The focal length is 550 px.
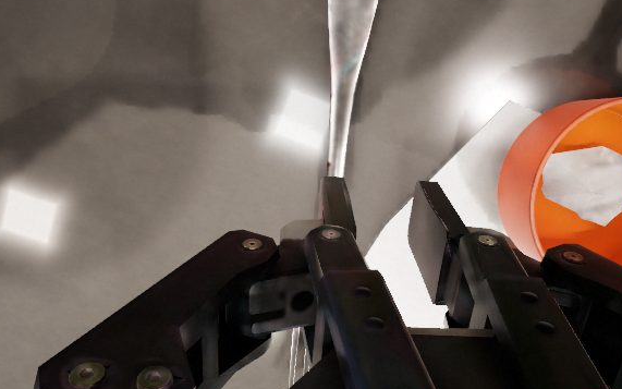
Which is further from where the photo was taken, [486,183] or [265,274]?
[486,183]

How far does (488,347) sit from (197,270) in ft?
0.187

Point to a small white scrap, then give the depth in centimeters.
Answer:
(595, 192), 22.1 centimeters

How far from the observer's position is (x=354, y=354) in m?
0.083

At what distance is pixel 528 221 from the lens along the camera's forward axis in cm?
19.5

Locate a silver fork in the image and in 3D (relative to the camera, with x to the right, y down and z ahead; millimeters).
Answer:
(358, 22), at (18, -65, 207)

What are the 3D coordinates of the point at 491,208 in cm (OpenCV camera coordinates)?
(7.9, 0.6, 24.0)

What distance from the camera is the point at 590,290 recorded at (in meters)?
0.117

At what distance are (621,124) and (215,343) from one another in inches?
7.61

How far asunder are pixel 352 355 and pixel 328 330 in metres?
0.020

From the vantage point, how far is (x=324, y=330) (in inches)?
4.05

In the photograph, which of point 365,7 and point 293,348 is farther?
point 293,348

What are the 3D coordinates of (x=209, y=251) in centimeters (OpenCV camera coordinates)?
(-2.2, 1.2, 11.6)

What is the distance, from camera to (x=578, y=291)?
119 millimetres

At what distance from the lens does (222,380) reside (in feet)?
0.379

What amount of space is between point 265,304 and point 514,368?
5.4 cm

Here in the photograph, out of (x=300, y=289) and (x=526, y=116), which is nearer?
(x=300, y=289)

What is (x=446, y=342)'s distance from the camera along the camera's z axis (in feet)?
0.325

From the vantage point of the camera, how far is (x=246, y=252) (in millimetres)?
117
